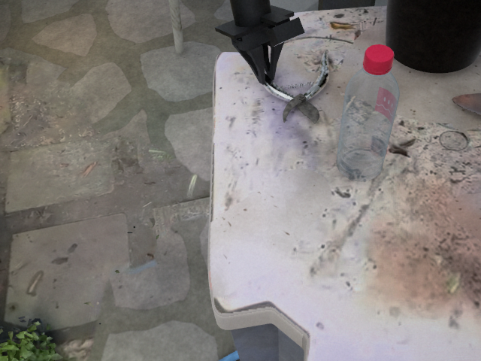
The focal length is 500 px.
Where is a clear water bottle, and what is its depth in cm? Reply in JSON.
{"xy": [368, 147], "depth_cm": 62.5}
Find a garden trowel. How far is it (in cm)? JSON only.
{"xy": [473, 102], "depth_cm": 76.1}
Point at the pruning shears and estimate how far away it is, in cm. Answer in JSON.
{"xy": [319, 84], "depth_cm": 79.1}
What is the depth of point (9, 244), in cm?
148.0
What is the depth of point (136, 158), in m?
1.651
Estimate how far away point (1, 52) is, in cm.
205.1
